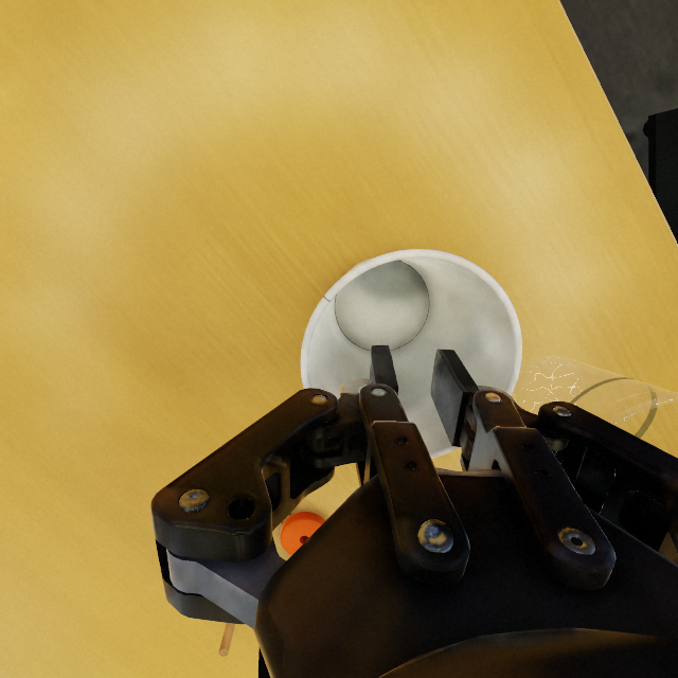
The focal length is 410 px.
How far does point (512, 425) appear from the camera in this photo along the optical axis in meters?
0.111

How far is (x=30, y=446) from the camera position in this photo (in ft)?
0.964

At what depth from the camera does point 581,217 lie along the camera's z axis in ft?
0.832

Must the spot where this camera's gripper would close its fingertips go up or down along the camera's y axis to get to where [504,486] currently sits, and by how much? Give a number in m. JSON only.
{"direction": "down", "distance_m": 0.021}

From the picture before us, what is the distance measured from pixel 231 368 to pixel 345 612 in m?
0.228

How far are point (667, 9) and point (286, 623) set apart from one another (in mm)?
1602

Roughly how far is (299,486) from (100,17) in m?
0.261

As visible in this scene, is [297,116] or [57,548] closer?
[297,116]

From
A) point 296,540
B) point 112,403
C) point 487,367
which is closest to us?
point 487,367

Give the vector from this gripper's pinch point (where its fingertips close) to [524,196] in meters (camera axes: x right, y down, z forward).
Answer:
(0.083, -0.098, 0.078)

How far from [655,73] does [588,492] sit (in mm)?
1478

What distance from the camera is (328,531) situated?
8.0cm

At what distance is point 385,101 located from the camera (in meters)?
0.232

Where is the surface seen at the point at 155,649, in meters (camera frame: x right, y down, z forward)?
(-0.159, 0.269, 0.357)

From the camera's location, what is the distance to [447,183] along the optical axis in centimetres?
24.6

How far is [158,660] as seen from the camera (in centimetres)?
36.1

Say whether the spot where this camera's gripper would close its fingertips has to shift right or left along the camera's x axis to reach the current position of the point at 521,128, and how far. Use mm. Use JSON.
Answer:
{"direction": "right", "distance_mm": 76}

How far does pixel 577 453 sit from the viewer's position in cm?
12.4

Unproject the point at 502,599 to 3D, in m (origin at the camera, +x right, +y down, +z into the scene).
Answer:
(0.027, 0.043, 0.068)

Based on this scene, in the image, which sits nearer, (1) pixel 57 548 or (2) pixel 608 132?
(2) pixel 608 132

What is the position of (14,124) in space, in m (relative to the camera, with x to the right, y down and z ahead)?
(-0.183, -0.121, 0.232)

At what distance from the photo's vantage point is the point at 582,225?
25.5 centimetres

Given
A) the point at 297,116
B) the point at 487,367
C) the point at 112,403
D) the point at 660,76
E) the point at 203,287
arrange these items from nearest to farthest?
the point at 487,367 → the point at 297,116 → the point at 203,287 → the point at 112,403 → the point at 660,76

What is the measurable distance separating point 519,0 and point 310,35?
0.112 m

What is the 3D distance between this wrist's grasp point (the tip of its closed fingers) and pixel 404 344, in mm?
98

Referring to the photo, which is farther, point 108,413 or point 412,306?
point 108,413

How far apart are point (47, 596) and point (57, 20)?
0.407m
